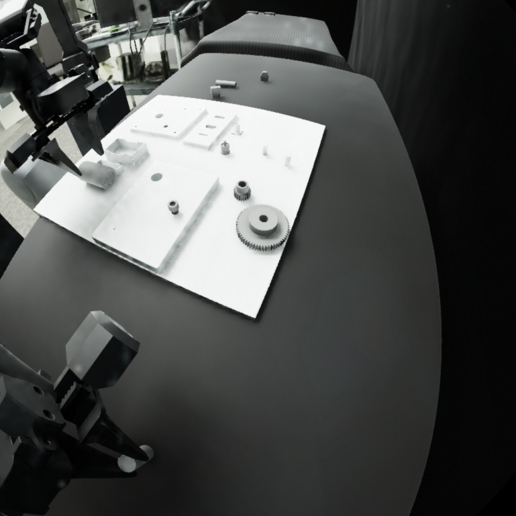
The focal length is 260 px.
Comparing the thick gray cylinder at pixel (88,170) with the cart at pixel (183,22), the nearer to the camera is the thick gray cylinder.
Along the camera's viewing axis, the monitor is 89 cm out.
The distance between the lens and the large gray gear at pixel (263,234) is 28 cm.
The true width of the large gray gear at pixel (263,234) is 6 cm.
